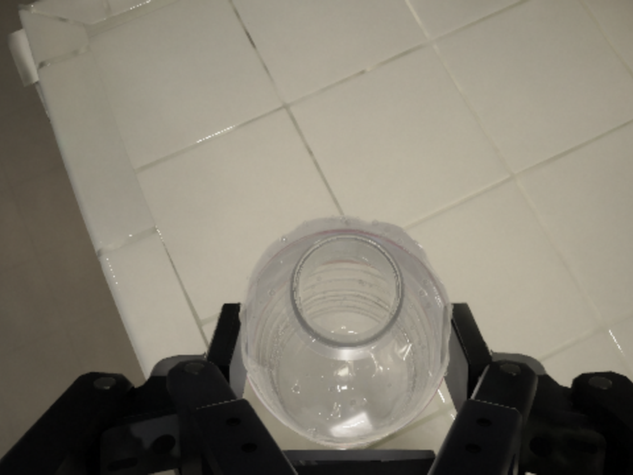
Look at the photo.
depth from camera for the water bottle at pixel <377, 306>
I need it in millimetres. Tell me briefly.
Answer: It's roughly 323 mm from the lens.
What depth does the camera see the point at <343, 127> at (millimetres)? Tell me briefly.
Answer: Its depth is about 498 mm.
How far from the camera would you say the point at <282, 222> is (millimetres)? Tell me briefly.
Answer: Somewhere near 480 mm.
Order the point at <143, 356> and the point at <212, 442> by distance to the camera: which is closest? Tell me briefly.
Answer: I'd say the point at <212, 442>.
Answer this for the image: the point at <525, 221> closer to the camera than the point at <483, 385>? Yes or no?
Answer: No.
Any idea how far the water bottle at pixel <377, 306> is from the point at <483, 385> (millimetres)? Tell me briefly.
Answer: Around 162 mm, point to point.
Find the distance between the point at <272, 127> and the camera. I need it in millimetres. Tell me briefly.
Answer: I'd say 499 mm.
